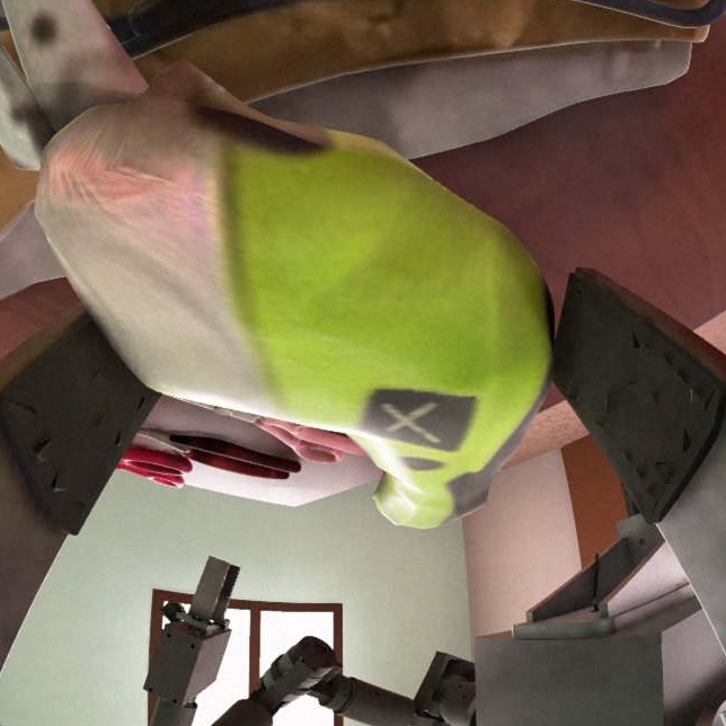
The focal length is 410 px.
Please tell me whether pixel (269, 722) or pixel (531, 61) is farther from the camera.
pixel (269, 722)
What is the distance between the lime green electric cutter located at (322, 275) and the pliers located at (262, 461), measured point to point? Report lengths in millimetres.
293
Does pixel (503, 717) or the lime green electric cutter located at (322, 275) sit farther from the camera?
pixel (503, 717)
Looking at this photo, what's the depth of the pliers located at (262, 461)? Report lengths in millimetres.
316
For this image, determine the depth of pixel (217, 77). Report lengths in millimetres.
72
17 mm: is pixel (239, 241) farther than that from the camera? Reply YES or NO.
YES
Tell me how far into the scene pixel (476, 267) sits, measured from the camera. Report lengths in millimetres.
60
